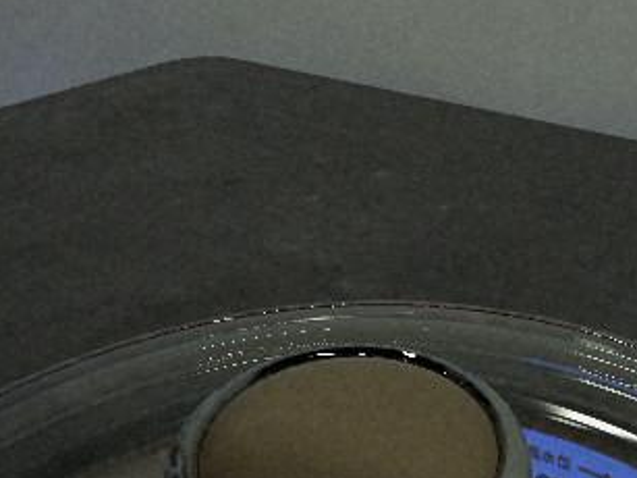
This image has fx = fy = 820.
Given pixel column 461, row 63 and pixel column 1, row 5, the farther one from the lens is pixel column 1, row 5.
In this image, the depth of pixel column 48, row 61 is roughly 129.5 cm.
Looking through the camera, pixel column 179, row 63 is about 100.4 cm away.
